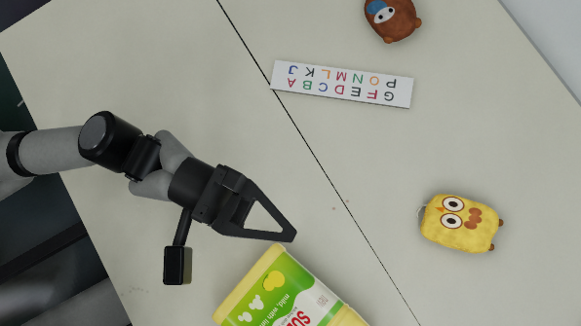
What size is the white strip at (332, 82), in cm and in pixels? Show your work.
Real span: about 23.2 cm
Opposite edges: (272, 74), (411, 93)
Span in the image = sqrt((411 - 272)^2 + (93 - 74)^2) = 140 px
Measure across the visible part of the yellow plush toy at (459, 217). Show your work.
Real span: about 7.7 cm
Opposite edges: (450, 248), (465, 198)
Span in the image = sqrt((465 - 450)^2 + (248 - 198)^2) = 52 px
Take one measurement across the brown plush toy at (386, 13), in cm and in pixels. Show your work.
Real span: about 7.7 cm
Opposite edges: (368, 23), (412, 1)
Span in the image = sqrt((412 - 368)^2 + (23 - 1)^2) = 49 px
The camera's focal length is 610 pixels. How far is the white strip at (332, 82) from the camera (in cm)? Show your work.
Depth = focal length * real span / span in the image = 610 * 23.2 / 140 = 101.1 cm
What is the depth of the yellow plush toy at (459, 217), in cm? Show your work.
Depth = focal length * real span / span in the image = 610 * 7.7 / 52 = 90.3 cm
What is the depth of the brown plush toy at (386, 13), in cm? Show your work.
Depth = focal length * real span / span in the image = 610 * 7.7 / 49 = 95.9 cm
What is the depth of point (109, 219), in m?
1.04
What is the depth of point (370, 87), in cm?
101.0
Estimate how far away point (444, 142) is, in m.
0.97
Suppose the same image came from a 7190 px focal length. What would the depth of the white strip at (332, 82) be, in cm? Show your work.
Depth = focal length * real span / span in the image = 7190 * 23.2 / 140 = 1191.5 cm
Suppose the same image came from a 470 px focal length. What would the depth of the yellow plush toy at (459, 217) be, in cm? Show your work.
Depth = focal length * real span / span in the image = 470 * 7.7 / 52 = 69.6 cm
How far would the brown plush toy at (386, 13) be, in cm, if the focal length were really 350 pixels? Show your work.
Depth = focal length * real span / span in the image = 350 * 7.7 / 49 = 55.0 cm
